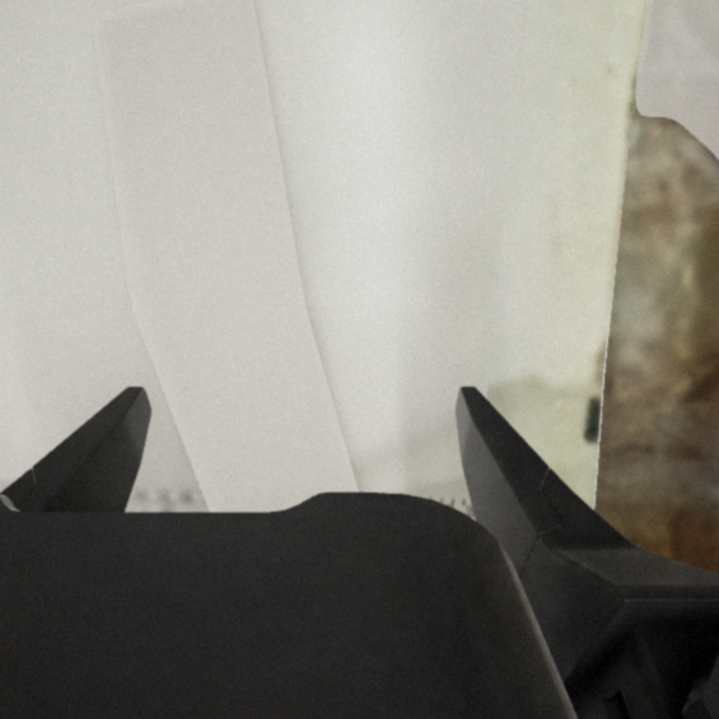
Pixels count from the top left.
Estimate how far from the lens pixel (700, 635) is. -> approximately 3.1in
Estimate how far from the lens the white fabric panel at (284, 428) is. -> approximately 9.0in
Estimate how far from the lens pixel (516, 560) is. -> approximately 4.3in
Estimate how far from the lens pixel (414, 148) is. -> approximately 8.3in
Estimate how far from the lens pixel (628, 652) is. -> approximately 3.1in
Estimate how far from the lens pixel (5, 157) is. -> approximately 8.1in
